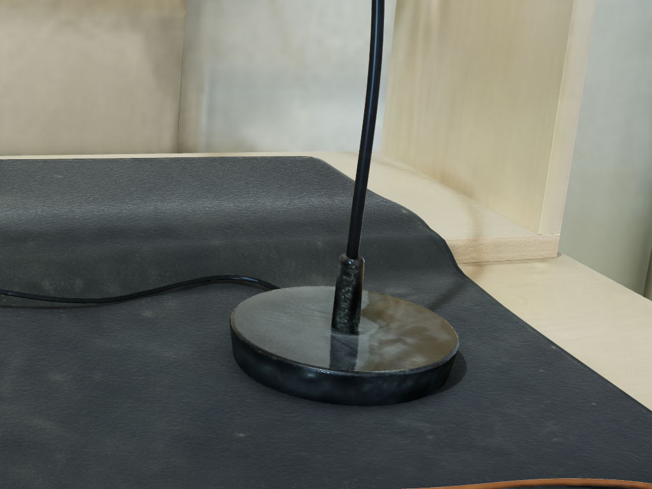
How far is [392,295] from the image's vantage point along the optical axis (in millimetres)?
764

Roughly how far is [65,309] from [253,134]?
0.408 metres

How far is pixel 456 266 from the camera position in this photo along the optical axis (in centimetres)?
81.9

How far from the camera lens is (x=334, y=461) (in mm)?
547

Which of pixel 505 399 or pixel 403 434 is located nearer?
pixel 403 434

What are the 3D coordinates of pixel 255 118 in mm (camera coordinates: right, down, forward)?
(-61, -108, 1060)

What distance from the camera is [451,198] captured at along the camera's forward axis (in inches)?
37.36

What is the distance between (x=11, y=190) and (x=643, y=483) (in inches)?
19.13

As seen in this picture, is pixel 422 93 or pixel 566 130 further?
pixel 422 93

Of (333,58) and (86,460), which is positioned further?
(333,58)

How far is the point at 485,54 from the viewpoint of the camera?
0.927m

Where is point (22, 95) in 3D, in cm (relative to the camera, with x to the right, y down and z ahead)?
(-23.0, -11.3, 93.8)

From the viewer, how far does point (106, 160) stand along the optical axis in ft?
3.114

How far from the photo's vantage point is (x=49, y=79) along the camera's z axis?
943mm

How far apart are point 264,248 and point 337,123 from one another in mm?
339

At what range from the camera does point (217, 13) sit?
1.017 m

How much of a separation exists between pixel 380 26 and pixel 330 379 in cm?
17.4
